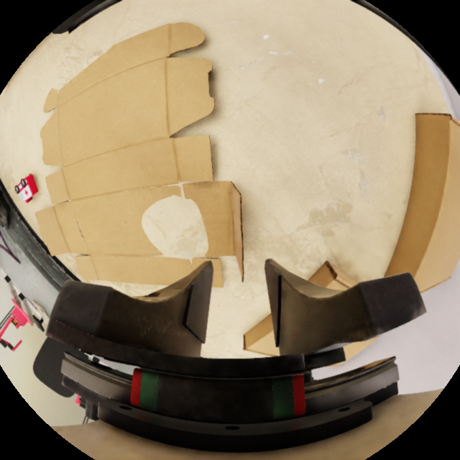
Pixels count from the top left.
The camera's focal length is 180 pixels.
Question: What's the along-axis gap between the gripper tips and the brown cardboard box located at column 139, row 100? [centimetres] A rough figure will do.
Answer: Around 11cm forward.

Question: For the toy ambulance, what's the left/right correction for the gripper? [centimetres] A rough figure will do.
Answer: Just about 35cm left.

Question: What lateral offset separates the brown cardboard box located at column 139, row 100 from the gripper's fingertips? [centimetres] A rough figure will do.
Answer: 10cm left.

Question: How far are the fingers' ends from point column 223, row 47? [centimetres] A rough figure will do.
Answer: It's 20cm.

